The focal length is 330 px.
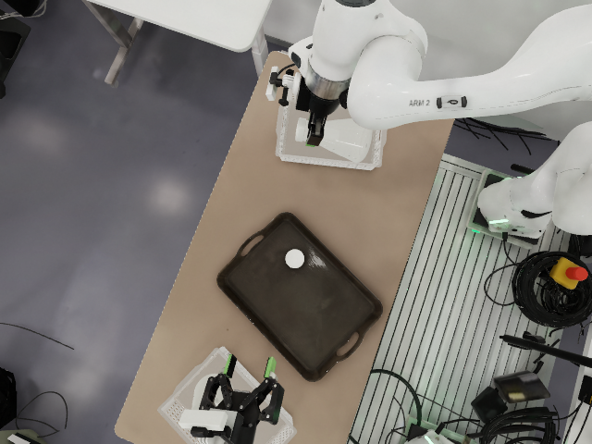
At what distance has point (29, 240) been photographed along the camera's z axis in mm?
1873

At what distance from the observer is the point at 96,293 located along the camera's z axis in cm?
182.8

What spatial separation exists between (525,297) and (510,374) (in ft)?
0.80

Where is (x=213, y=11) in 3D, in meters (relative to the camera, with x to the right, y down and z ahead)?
(-0.261, -0.664, 1.032)

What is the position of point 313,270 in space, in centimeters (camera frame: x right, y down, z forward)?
(4.8, 13.7, 92.1)

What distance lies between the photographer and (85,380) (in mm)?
1772

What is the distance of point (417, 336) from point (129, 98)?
2001mm

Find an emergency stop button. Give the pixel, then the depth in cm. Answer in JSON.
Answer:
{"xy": [560, 271], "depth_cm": 98.4}

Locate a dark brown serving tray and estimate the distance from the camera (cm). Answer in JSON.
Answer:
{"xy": [329, 317], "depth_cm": 90.5}

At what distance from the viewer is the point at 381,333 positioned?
2.960 feet

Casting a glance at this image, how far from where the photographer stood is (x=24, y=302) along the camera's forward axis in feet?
6.00

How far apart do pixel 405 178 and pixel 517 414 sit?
2.532 feet

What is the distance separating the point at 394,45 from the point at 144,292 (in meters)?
1.80

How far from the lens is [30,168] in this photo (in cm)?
192.6

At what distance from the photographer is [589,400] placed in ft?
2.96

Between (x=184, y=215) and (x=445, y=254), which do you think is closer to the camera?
(x=445, y=254)

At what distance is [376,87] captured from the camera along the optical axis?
44.2 centimetres

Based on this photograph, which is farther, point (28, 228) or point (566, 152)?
point (28, 228)
